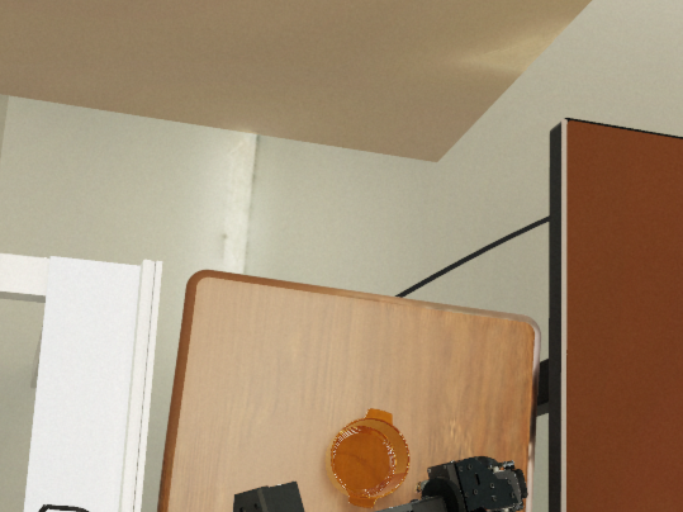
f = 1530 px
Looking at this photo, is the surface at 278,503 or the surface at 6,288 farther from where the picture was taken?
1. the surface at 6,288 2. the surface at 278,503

1

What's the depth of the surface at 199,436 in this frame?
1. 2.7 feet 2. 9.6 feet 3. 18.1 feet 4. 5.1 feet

4

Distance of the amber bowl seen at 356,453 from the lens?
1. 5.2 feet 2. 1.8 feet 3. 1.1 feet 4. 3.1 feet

1

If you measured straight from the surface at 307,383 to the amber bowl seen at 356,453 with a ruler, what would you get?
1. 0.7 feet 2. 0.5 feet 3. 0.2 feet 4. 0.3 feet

4

